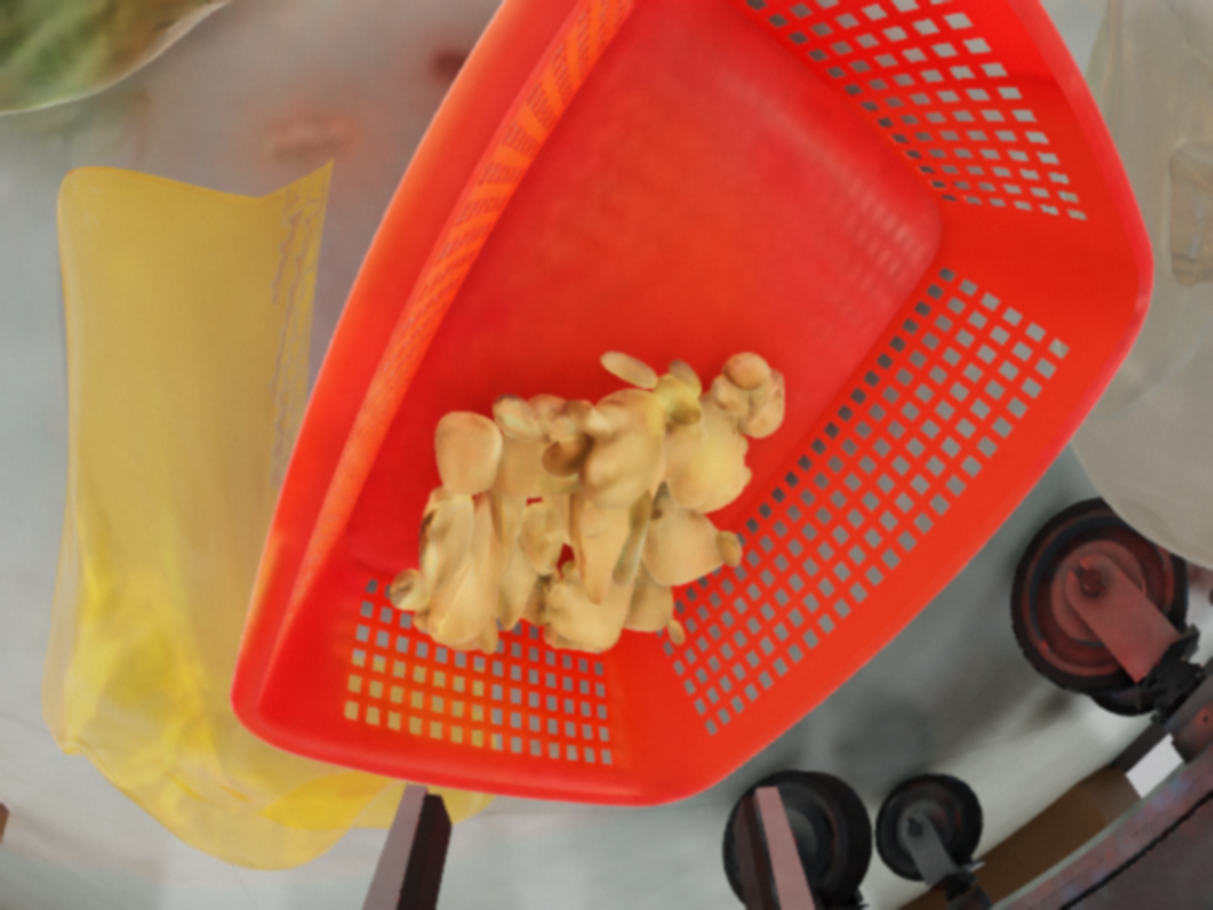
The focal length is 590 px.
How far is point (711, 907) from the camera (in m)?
0.844
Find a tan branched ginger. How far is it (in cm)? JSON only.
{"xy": [611, 429], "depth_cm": 20.3}
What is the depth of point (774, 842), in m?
0.084
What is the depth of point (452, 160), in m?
0.092
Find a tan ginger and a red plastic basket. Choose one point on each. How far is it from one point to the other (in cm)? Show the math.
Tan ginger: at (469, 461), depth ≈ 20.2 cm
Red plastic basket: at (620, 220), depth ≈ 20.0 cm
Gap across the image ≈ 10.2 cm
Depth gap = 20.2 - 20.0 = 0.2 cm
Total distance = sqrt(gap across the image^2 + depth gap^2) = sqrt(10.2^2 + 0.2^2) = 10.2 cm
